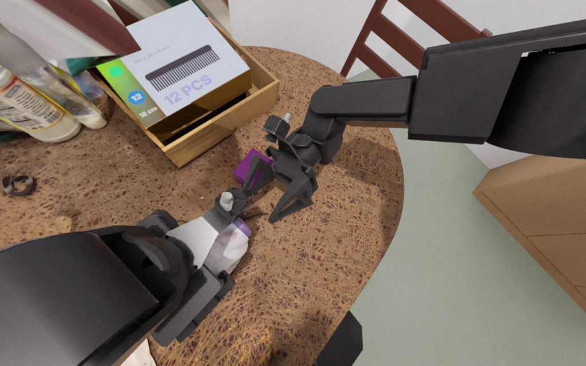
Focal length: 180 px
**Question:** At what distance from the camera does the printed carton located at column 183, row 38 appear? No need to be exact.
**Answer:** 40 centimeters

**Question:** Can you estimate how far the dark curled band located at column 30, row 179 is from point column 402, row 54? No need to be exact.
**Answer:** 119 centimeters

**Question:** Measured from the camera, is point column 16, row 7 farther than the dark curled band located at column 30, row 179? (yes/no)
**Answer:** No

